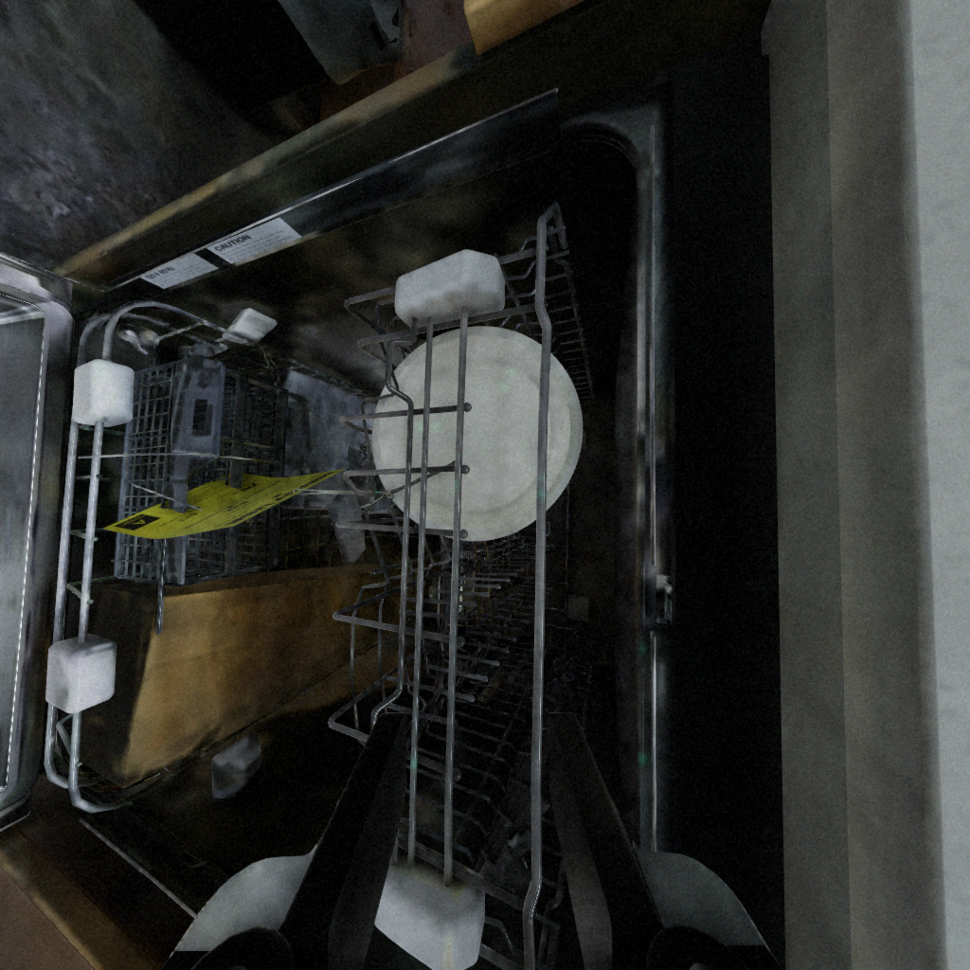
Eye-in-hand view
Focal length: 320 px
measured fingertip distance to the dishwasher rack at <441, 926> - 0.190 m
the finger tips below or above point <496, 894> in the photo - Above
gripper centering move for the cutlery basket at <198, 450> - 0.280 m left / 0.100 m up
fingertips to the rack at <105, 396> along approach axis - 0.204 m
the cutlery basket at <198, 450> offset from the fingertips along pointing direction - 0.234 m
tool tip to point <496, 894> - 0.190 m
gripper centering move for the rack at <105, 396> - 0.336 m left / 0.144 m up
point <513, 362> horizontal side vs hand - Right
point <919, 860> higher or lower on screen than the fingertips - Lower
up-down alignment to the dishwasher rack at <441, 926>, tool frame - 0.165 m down
